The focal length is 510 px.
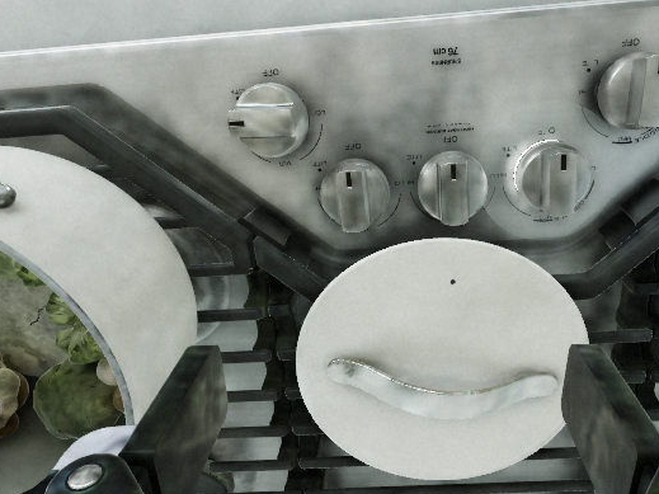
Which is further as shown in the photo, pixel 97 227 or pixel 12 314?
pixel 12 314

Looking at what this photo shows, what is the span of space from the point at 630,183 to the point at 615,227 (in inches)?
1.37

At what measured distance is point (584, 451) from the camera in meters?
0.108

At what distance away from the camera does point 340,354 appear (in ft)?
1.130

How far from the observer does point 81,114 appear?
0.325 metres

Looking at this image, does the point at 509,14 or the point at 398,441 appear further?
the point at 398,441

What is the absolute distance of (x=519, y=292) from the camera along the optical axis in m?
0.308

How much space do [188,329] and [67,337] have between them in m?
0.072

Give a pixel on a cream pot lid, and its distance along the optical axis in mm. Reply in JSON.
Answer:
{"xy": [390, 353], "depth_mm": 338}

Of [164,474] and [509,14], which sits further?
[509,14]

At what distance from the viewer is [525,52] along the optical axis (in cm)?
29.8

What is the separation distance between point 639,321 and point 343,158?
0.233m

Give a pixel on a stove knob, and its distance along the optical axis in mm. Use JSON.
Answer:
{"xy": [545, 186], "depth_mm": 291}

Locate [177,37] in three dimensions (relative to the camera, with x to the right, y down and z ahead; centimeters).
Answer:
(-9.3, -13.0, 33.0)

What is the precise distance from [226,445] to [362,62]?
366 mm

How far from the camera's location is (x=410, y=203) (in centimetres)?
33.8

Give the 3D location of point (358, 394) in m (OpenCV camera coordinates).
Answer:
(0.022, 0.104, 0.355)

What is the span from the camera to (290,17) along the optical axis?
0.319 meters

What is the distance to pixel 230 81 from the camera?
0.332 meters
